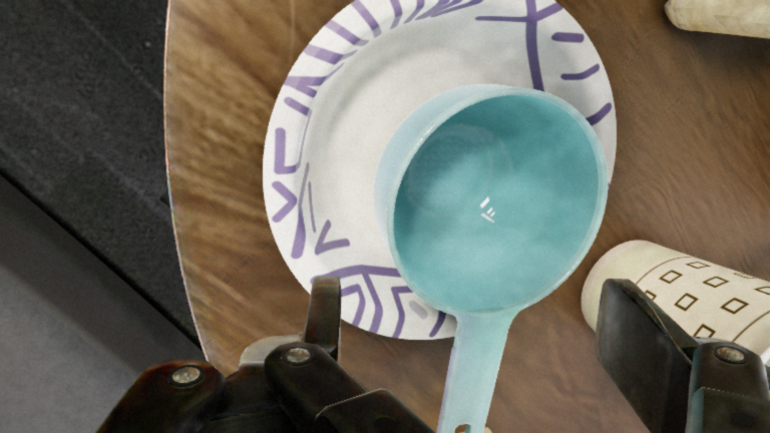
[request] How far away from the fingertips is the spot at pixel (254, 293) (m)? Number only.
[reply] 0.143
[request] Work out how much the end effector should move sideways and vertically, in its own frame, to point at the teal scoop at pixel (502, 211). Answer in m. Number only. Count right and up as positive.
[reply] (+0.039, -0.016)
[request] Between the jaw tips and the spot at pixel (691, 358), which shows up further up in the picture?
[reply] the jaw tips
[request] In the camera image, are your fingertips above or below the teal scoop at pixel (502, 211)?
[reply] below
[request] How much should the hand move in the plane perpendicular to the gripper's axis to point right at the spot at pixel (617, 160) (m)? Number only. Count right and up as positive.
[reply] (+0.102, +0.001)
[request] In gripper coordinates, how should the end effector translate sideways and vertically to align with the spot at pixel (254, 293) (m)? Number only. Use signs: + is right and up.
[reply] (-0.073, -0.046)
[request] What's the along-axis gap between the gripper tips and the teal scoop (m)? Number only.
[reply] 0.130
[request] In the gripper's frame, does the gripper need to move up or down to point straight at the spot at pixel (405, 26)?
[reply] up
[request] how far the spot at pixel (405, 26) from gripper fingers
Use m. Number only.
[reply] 0.126
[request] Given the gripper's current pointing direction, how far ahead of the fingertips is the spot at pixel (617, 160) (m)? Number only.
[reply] 0.159
